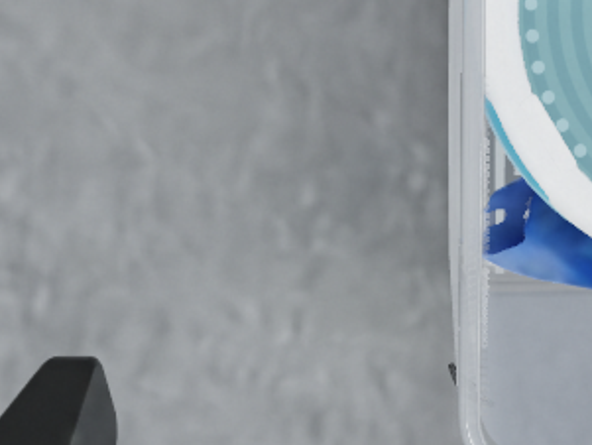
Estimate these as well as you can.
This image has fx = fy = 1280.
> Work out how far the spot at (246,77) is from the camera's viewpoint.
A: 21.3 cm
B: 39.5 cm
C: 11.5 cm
A
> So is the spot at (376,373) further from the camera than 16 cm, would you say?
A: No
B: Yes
B
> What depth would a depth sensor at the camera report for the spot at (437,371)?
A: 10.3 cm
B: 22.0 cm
B
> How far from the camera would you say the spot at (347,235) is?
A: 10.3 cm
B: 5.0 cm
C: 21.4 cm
C
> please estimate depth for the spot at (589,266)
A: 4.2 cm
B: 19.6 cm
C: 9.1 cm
B
